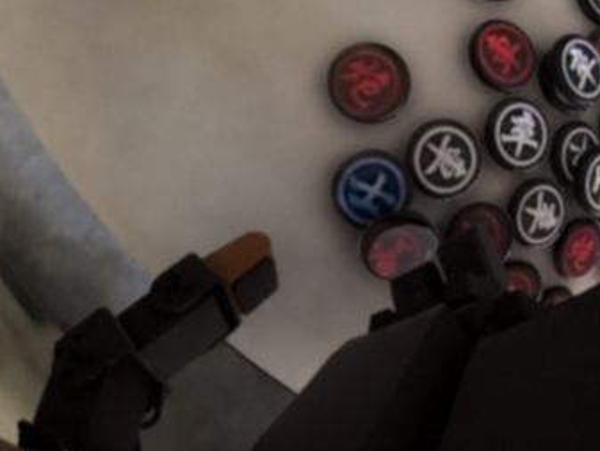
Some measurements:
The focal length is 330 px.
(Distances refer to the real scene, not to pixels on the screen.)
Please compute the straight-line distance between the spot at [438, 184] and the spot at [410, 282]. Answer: 55 mm
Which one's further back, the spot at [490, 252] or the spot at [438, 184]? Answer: the spot at [438, 184]
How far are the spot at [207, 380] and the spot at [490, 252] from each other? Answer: 288 mm
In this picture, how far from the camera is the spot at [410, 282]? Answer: 150 mm
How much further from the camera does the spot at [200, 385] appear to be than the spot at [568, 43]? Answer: 185 mm
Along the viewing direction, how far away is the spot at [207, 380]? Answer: 304 mm
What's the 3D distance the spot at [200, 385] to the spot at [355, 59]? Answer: 322 mm
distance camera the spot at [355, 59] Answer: 154 mm
